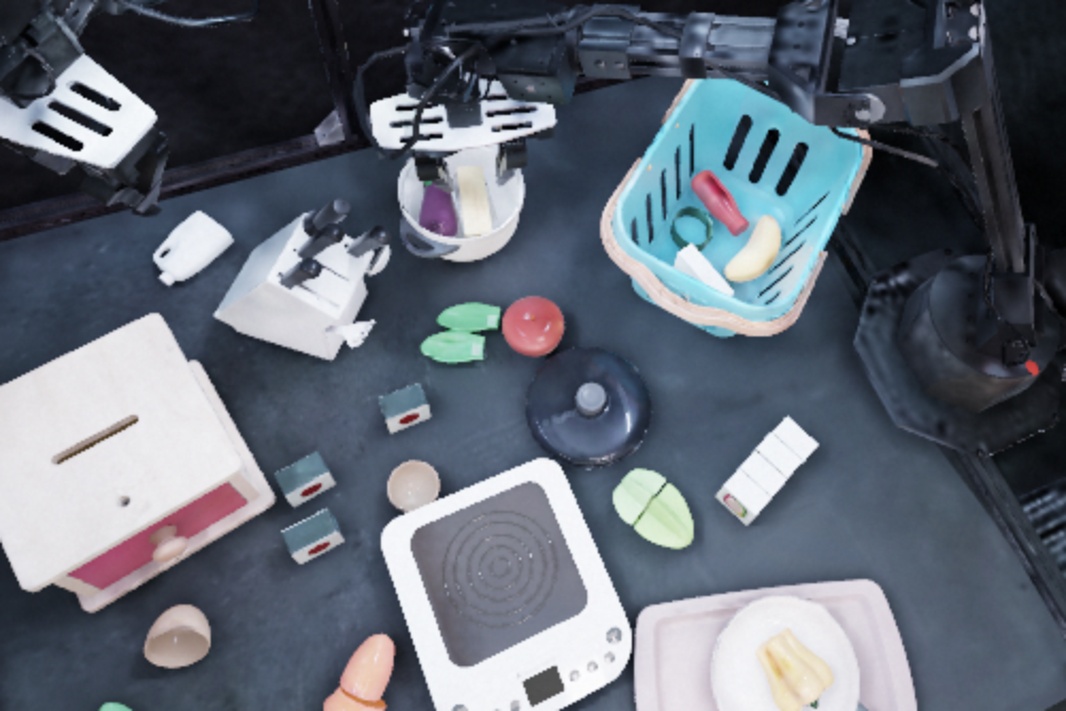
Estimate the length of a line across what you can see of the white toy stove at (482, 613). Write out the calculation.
True span ≈ 15.1 cm
Edges: (415, 642), (601, 564)
Span in pixels = √((601 - 415)² + (642 - 564)²) = 202 px
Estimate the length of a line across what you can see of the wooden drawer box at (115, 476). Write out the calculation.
True span ≈ 18.0 cm
Edges: (57, 360), (162, 570)
Span in pixels = √((162 - 57)² + (570 - 360)²) = 235 px
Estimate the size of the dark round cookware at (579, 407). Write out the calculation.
True span ≈ 11.3 cm
Edges: (525, 407), (651, 407)
Span in pixels = 651 - 525 = 126 px
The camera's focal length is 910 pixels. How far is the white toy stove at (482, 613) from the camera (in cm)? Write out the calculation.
Depth = focal length · true span / span in pixels = 910 · 15.1 / 202 = 68.0 cm
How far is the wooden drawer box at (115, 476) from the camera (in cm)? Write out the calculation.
Depth = focal length · true span / span in pixels = 910 · 18.0 / 235 = 69.7 cm
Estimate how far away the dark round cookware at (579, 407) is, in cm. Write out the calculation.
Depth = focal length · true span / span in pixels = 910 · 11.3 / 126 = 81.6 cm
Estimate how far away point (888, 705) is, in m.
0.738
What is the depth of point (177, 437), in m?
0.655
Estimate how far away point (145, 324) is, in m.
0.692
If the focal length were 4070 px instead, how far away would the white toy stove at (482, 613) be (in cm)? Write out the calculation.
Depth = focal length · true span / span in pixels = 4070 · 15.1 / 202 = 304.2 cm
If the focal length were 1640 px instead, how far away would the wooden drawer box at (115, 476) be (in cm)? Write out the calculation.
Depth = focal length · true span / span in pixels = 1640 · 18.0 / 235 = 125.6 cm
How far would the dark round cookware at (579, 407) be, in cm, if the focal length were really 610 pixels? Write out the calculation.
Depth = focal length · true span / span in pixels = 610 · 11.3 / 126 = 54.7 cm
